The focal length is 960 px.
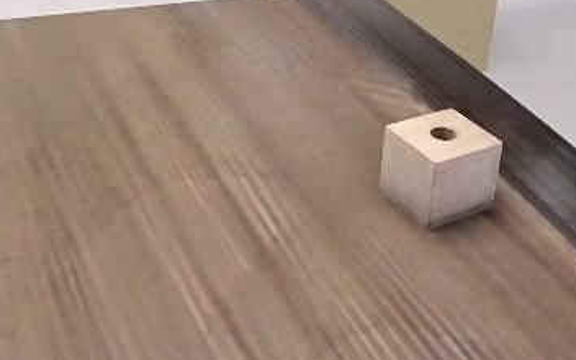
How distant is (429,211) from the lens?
324 millimetres

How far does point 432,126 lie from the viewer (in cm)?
33.4

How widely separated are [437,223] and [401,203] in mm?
16

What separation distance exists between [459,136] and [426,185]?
0.023 meters

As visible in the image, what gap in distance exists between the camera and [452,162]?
31.7 cm

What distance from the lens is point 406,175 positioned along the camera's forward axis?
330 mm

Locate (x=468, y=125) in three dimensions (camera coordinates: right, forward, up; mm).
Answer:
(64, 336, 19)

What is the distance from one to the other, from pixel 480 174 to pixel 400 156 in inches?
1.12

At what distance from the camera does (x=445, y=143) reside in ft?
1.065

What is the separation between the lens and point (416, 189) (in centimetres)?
32.7

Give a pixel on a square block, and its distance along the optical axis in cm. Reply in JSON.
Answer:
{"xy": [444, 184], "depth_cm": 32.0}

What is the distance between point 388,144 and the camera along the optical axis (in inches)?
13.18

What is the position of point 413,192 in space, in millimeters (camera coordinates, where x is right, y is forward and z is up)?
(43, 329, -4)

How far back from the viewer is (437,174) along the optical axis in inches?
12.45

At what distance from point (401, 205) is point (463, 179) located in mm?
25
